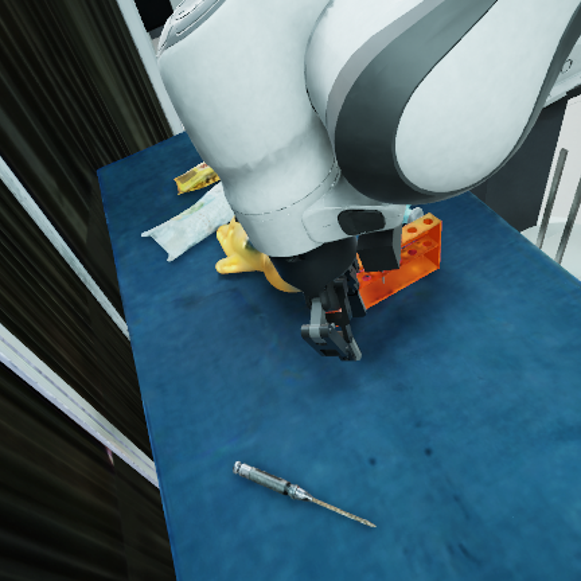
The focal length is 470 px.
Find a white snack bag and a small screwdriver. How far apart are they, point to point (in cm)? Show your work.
White snack bag: at (174, 238), depth: about 86.5 cm
Small screwdriver: at (287, 487), depth: about 52.5 cm
Gap across the image: about 35.8 cm
Depth gap = 86.5 - 52.5 = 34.0 cm
Total distance = sqrt(gap across the image^2 + depth gap^2) = sqrt(35.8^2 + 34.0^2) = 49.4 cm
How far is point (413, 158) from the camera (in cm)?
21.7
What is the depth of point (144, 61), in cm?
123.3
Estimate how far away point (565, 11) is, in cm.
19.5
